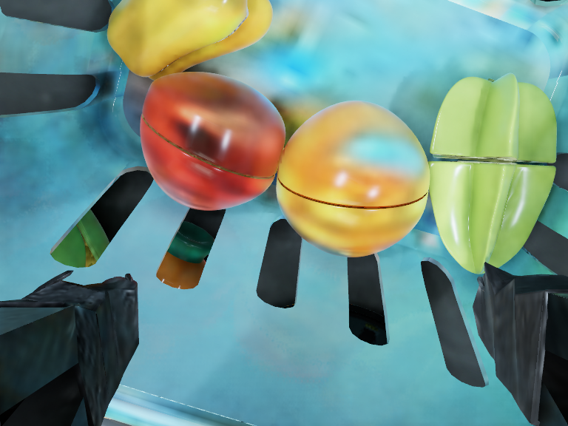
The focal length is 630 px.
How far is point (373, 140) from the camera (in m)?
0.218
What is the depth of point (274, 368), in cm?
17.9
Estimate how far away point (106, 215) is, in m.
0.280
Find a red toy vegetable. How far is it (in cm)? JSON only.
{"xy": [234, 117], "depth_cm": 21.5}
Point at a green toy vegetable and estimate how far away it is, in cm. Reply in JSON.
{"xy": [476, 120], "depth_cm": 23.8}
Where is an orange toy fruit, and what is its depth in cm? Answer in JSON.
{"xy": [366, 222], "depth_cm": 21.9}
